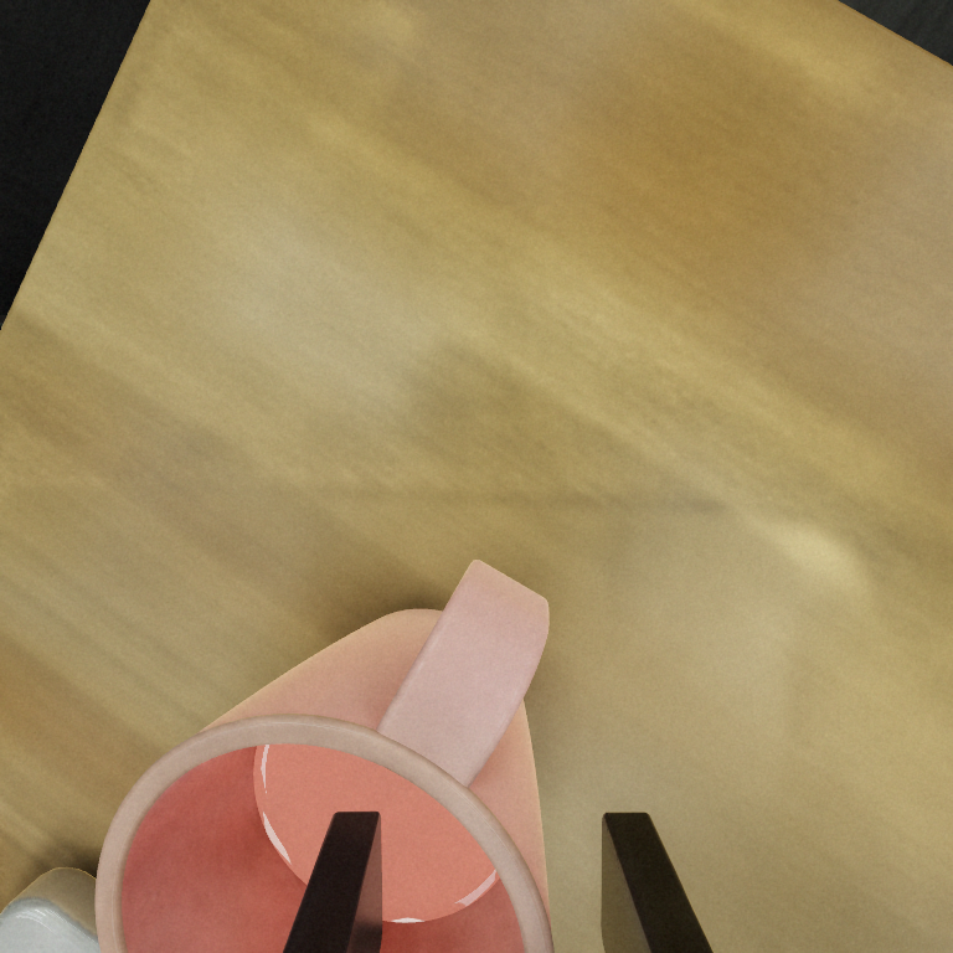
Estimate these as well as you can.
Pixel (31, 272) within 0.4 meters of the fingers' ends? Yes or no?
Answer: yes
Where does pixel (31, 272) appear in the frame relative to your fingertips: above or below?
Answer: above
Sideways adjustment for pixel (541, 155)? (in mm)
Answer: 12 millimeters to the right
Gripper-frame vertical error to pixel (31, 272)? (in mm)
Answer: 109 millimeters up
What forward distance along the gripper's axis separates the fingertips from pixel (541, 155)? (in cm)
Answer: approx. 4.4 centimeters
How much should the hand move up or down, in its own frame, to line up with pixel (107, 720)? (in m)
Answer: 0.011 meters down
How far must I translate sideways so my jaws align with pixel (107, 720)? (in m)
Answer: 0.104 meters to the left
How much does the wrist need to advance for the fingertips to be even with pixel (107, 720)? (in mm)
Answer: approx. 65 millimeters
